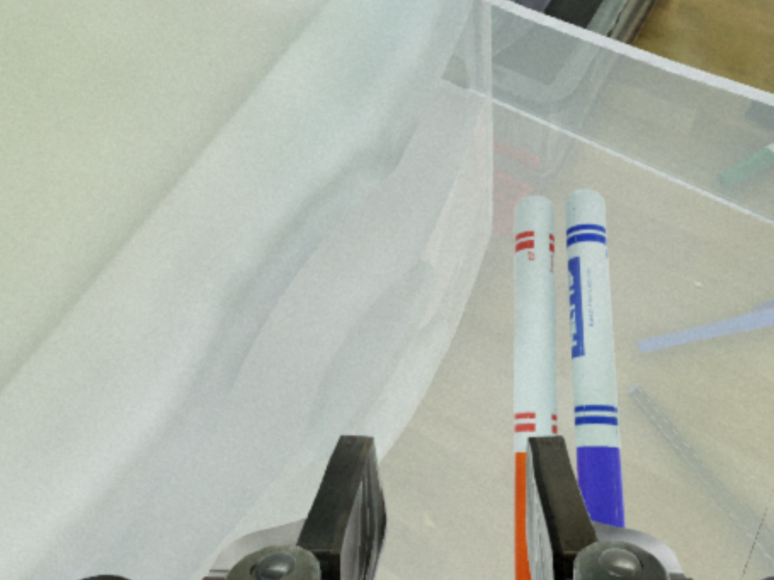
Q1. Alignment to the white marker at pixel column 533, row 240, two components please: lateral and vertical.
(A) 1.1 inches right, 1.4 inches down
(B) 1.1 inches left, 1.4 inches up
(C) 1.1 inches right, 1.4 inches up
(D) 1.1 inches left, 1.4 inches down
A1. (C) 1.1 inches right, 1.4 inches up

Q2. my fingertips and the surface at column 279, row 67, less than 4 inches apart?
(A) Yes
(B) No
A2. (B) No

Q3. Forward distance along the tool axis, fingertips to the white marker at pixel column 533, row 240?
(A) 2.1 inches
(B) 3.0 inches
(C) 4.3 inches
(D) 6.1 inches
A3. (C) 4.3 inches

